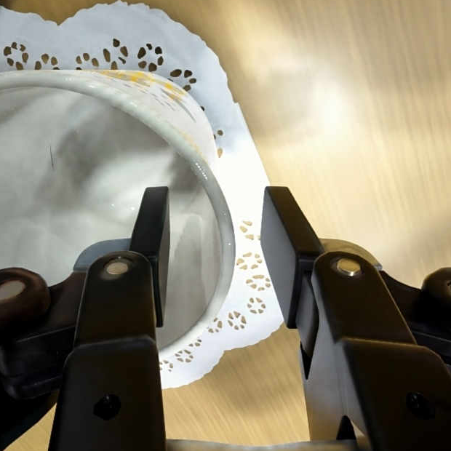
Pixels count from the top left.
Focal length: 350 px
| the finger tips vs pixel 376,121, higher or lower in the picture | Lower |
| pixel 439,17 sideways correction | Right 3.7 inches |
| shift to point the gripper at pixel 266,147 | Right 1.1 inches, then up 0.0 inches |
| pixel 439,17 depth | 5.7 inches |
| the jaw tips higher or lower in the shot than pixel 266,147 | Lower |
